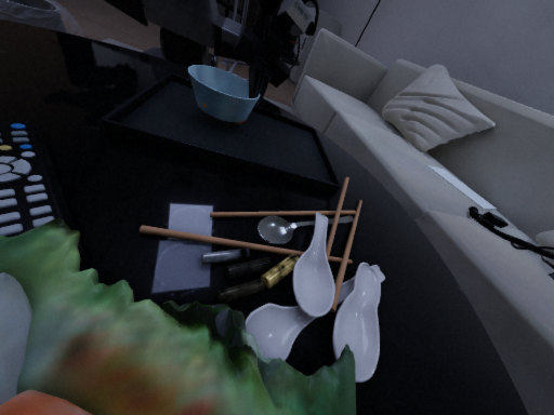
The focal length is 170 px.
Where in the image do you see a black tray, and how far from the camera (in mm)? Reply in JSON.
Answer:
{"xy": [287, 144], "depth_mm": 364}

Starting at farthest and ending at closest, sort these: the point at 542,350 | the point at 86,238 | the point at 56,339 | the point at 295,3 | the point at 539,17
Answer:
1. the point at 539,17
2. the point at 542,350
3. the point at 295,3
4. the point at 86,238
5. the point at 56,339

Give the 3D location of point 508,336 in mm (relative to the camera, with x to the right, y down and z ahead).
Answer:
(490, 275, 356)

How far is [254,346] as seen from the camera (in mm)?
111

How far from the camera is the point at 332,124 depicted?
1.005m

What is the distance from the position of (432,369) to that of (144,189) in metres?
0.355

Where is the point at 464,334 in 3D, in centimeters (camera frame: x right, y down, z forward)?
(24.2, 16.4, 21.6)

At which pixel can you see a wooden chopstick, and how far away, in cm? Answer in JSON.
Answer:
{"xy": [329, 212], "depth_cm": 26.4}

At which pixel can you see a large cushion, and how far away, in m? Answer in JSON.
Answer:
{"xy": [433, 117], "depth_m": 1.000}

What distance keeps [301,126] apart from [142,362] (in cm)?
48.5

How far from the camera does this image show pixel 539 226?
719mm

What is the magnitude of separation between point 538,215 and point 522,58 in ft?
2.972

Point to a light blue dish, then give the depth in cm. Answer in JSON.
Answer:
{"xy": [224, 90], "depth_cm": 33.4}

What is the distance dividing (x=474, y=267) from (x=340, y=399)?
53.7cm

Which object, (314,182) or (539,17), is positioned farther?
(539,17)

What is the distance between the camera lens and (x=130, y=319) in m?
0.086

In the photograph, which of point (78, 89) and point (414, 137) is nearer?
point (78, 89)

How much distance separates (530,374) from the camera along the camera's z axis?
328mm

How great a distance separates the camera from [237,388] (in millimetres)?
86

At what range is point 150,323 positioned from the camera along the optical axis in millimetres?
88

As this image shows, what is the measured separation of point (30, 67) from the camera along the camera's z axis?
237 mm
